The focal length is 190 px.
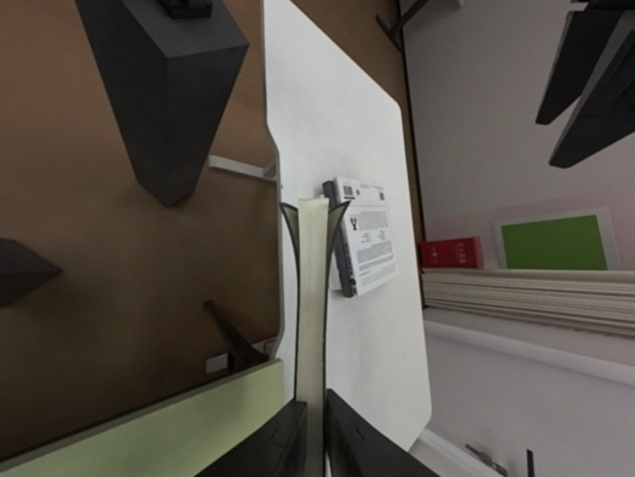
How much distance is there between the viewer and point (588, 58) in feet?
0.481

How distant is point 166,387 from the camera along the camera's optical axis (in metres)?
0.745

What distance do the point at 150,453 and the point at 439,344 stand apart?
5.785 feet

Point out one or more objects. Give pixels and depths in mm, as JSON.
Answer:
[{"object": "white book", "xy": [356, 223], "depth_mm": 411}, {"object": "dark grey book", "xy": [310, 363], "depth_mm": 85}]

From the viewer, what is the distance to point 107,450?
0.187 m

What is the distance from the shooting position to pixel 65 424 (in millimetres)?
588

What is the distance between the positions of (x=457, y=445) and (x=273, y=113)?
1.163 metres

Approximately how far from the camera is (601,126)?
0.343ft

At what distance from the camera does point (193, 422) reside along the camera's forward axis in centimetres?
23.1

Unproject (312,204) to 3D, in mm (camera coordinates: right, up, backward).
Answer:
(-2, 18, -97)

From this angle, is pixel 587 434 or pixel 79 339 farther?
pixel 587 434

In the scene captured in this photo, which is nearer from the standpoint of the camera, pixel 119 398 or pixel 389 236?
pixel 389 236

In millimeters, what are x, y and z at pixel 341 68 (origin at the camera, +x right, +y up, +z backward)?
(69, 489, -536)

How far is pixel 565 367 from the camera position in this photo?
1095 mm

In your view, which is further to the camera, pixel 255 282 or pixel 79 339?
pixel 255 282

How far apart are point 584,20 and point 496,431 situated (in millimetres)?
1148

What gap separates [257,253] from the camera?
1039 millimetres

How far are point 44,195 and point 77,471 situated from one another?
87.9 cm
